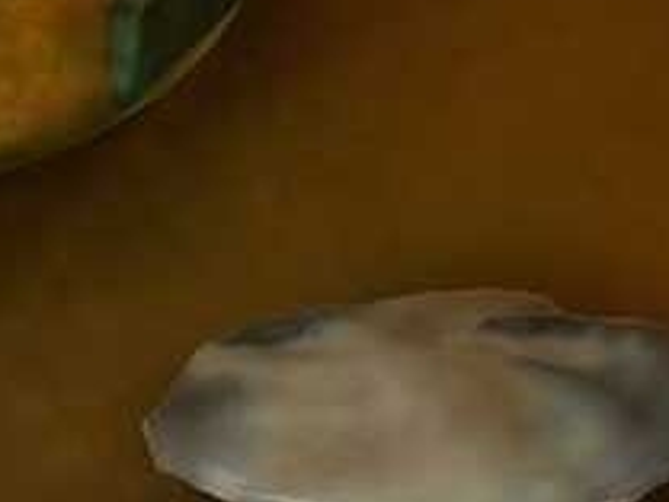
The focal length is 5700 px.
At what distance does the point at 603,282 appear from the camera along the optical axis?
55.0 cm

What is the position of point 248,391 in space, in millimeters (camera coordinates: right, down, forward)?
(-8, 13, 521)

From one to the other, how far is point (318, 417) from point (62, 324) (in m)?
0.04

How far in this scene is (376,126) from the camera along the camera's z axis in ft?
1.86

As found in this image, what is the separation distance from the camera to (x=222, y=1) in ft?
1.82

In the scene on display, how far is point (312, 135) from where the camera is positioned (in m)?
0.57

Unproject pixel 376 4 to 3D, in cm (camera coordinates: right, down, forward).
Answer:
(0.4, -2.5, 58.1)

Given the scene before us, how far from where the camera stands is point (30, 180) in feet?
1.85

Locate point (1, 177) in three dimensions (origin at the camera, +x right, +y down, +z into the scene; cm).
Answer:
(-3.3, -0.7, 56.3)

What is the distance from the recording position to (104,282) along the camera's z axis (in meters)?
0.55

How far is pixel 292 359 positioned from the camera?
0.52 metres

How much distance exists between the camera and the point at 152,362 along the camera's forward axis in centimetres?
54.4

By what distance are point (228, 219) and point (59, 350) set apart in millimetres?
24

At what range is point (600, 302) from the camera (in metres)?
0.55

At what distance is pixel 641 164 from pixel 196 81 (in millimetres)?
46
